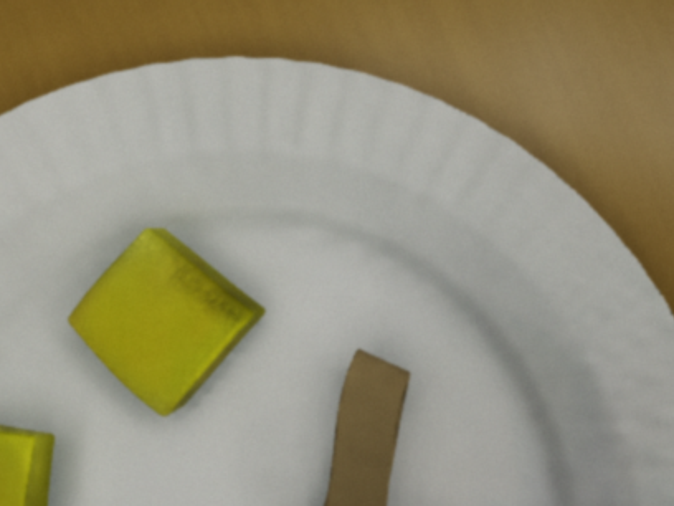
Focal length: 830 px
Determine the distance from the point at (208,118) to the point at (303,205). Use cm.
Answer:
3.1
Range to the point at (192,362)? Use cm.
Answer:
19.0
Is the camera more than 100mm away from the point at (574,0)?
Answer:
yes
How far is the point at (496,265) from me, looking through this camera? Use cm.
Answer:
19.3
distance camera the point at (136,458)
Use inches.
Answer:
7.9
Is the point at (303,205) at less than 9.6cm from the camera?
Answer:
no
